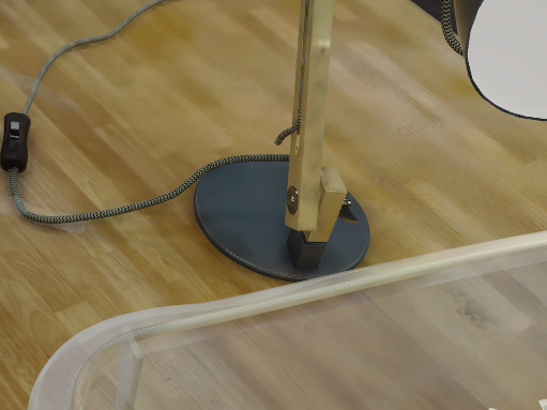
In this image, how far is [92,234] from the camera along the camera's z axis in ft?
2.597

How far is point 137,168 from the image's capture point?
0.864m

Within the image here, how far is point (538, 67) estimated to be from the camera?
512 millimetres

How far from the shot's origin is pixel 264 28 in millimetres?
1086

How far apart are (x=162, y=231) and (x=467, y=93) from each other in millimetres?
421

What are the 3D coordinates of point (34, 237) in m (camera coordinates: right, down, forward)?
(-0.178, 0.024, 0.774)

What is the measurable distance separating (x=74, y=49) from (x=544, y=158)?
46.4cm

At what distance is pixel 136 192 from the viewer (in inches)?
33.15

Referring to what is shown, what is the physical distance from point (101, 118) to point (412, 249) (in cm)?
28.9

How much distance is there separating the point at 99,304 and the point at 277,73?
1.224 ft

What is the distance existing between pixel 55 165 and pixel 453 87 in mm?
450

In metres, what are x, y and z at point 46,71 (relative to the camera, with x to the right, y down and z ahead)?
(-0.202, -0.119, 0.932)

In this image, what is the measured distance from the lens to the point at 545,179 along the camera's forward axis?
1010 millimetres

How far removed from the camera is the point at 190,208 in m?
0.844

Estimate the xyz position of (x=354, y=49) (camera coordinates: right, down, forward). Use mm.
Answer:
(84, -161, 1100)

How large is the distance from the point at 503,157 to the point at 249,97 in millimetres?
252

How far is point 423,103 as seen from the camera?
1056 millimetres

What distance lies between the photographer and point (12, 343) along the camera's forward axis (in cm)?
69.3

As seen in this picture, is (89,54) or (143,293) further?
(89,54)
